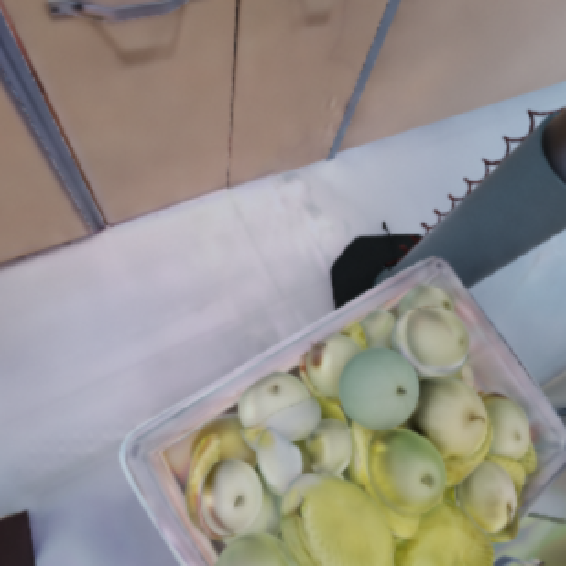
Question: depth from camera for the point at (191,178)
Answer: 1.31 m

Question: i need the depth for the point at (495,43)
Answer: 1.38 m

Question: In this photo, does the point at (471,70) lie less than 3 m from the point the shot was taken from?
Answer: yes

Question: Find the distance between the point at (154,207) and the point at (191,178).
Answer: 0.15 m

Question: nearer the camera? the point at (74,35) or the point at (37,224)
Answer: the point at (74,35)

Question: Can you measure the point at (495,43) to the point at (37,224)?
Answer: 1.46 m

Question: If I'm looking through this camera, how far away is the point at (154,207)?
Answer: 1.37 m

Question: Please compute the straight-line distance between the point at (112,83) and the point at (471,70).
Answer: 1.19 m

